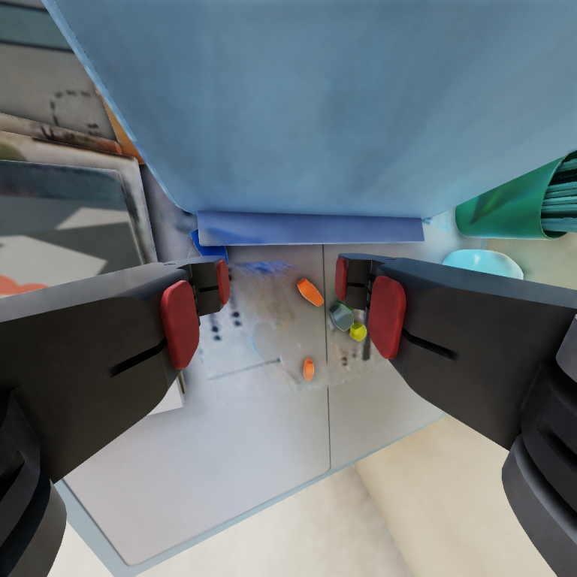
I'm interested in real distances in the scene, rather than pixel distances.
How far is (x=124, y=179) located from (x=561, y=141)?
33.1cm

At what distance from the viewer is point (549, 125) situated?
110 millimetres

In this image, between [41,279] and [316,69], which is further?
[41,279]

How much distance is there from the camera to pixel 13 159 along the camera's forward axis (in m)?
0.128

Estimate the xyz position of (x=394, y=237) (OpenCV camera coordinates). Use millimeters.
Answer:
(133, -64, 223)

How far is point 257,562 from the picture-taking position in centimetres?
78.5

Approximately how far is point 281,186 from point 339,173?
0.148 feet

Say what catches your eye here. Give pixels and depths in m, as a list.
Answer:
- book (83, 158): 0.139 m
- booklet (28, 127): 0.131 m
- orange toy (312, 293): 0.229 m
- grey toy (337, 311): 0.249 m

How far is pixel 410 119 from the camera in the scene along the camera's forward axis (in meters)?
0.096

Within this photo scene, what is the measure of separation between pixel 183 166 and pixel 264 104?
6.3 centimetres

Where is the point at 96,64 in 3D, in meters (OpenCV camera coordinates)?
(-0.068, -0.079, 0.063)

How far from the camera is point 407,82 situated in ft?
0.258

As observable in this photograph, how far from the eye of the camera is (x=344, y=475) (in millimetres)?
1031

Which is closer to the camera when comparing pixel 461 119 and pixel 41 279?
pixel 461 119

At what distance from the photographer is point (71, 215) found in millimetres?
140

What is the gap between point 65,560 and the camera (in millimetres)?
842

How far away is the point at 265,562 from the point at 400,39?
4.882 ft

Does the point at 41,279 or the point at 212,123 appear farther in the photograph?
the point at 41,279
